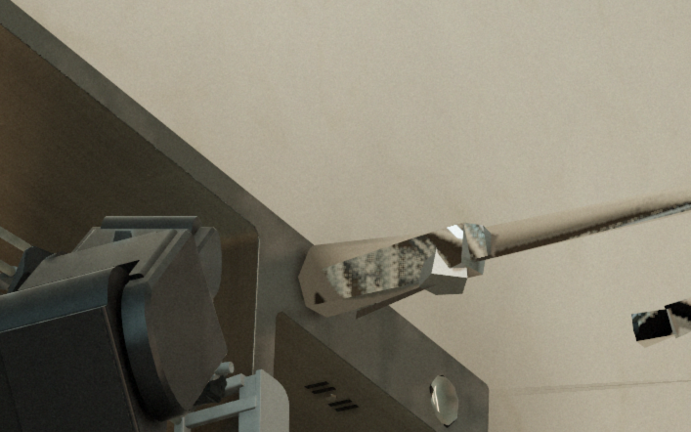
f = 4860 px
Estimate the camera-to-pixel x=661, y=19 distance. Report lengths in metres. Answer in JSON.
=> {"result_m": 4.21}
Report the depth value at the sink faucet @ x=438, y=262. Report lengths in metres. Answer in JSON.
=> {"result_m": 3.48}
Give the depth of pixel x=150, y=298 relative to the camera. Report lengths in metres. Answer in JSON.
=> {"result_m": 2.72}
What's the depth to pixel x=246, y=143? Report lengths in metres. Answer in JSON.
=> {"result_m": 3.51}
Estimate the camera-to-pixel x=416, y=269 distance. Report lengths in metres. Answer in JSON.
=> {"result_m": 3.49}
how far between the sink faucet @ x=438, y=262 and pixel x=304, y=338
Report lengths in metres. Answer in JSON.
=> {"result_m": 0.13}
